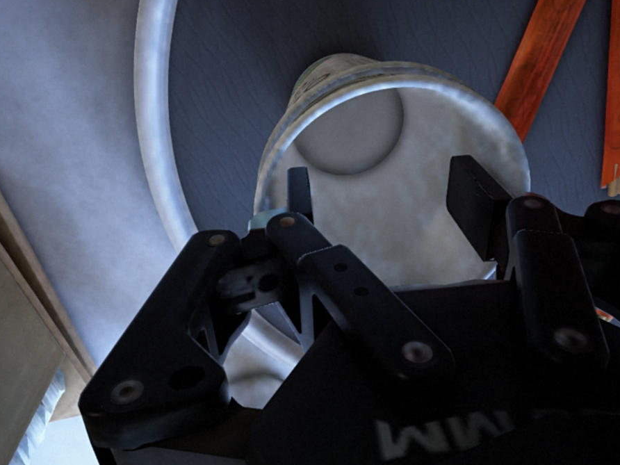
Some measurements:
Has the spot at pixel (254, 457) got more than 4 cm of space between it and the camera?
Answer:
Yes
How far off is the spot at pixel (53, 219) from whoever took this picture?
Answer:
That's 31.0 cm.
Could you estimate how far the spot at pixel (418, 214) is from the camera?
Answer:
Approximately 20.5 cm.
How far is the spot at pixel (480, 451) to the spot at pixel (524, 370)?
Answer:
They're about 4.1 cm apart.
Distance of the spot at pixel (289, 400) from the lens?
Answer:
About 7.9 cm.
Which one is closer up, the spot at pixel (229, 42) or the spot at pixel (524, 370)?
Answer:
the spot at pixel (524, 370)
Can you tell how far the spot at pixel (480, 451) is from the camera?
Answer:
Estimated at 4.5 cm.
